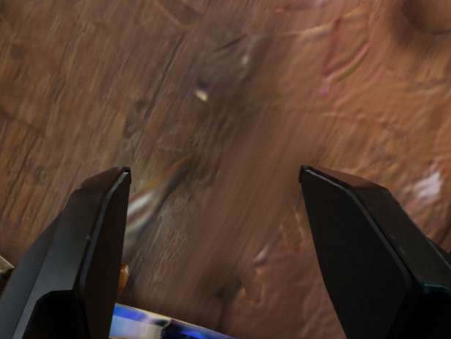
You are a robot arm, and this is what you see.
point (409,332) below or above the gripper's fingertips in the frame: below
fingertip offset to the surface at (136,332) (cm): left: 3 / down: 9 / forward: 1
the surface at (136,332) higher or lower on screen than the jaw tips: lower
